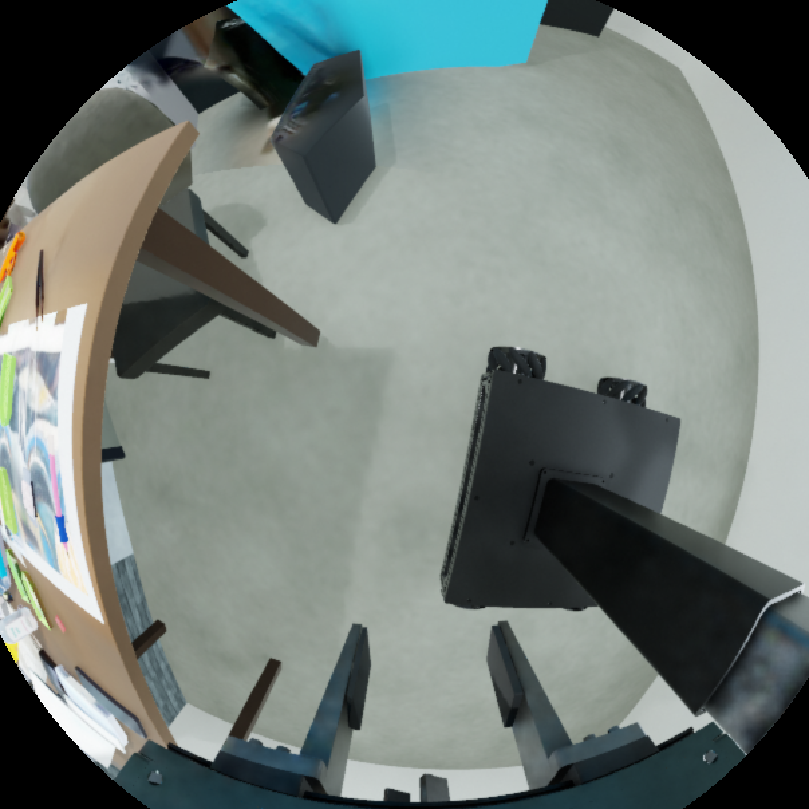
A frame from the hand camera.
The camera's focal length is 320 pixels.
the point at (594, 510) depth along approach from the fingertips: 32.5 cm
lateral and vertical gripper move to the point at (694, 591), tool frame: right 27.5 cm; down 7.8 cm
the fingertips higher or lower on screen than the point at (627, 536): lower
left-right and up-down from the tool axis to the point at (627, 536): right 27.6 cm; down 6.8 cm
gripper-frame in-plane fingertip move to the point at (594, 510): right 27.7 cm; down 6.3 cm
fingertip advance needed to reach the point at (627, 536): 22.6 cm
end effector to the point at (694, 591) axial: 8.5 cm
